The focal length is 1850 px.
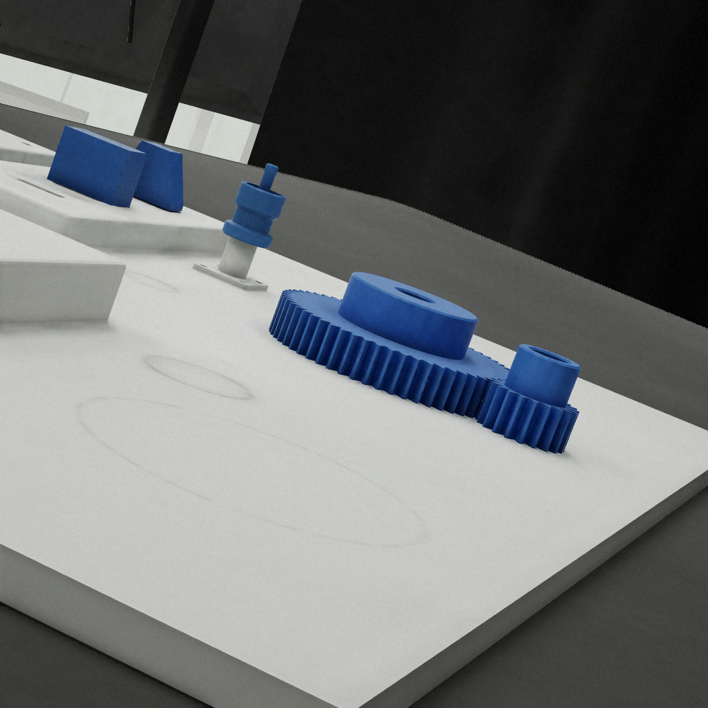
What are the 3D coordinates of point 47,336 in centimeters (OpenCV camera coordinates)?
(-5.8, -0.3, 35.2)

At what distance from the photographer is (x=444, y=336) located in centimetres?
44.4

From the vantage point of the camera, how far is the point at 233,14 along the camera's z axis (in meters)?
2.454

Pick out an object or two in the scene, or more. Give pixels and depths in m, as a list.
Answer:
- blue angular block (93, 157): 0.511 m
- small blue gear (537, 412): 0.429 m
- large blue gear (427, 347): 0.443 m
- blue stepped cylinder (255, 225): 0.509 m

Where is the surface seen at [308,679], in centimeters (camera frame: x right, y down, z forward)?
(-0.5, 3.8, 21.6)

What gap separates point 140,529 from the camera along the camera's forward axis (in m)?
0.250

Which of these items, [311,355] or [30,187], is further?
[30,187]

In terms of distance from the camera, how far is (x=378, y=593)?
0.262 m

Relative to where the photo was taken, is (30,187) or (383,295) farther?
(30,187)

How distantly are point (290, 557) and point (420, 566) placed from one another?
2.9cm

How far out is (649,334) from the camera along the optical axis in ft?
3.027

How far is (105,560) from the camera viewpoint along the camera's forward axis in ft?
0.761

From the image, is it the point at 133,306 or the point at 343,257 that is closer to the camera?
the point at 133,306

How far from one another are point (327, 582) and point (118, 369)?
10.1cm

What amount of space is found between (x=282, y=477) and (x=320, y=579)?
5.4cm

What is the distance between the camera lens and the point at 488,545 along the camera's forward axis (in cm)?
31.6

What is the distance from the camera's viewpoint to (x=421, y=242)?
38.03 inches

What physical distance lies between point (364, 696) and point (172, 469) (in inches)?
3.16
